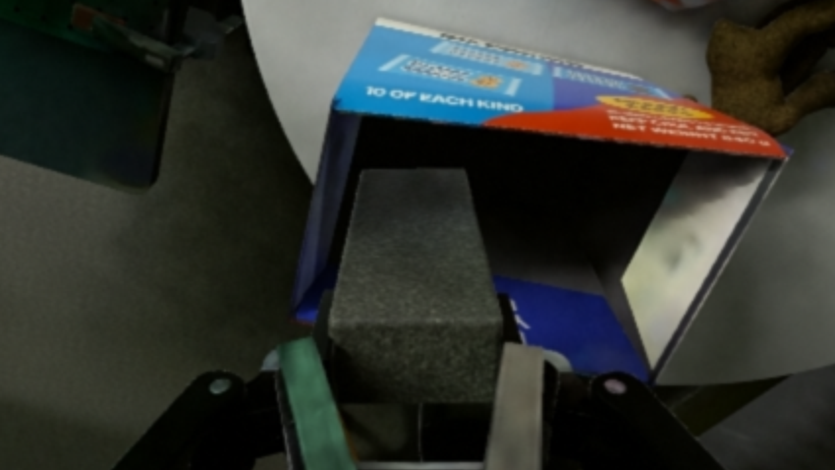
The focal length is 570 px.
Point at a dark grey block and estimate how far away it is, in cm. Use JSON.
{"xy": [415, 331], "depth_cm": 16.2}
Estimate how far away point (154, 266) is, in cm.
182.0
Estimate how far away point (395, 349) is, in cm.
16.5
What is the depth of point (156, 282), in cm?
184.4
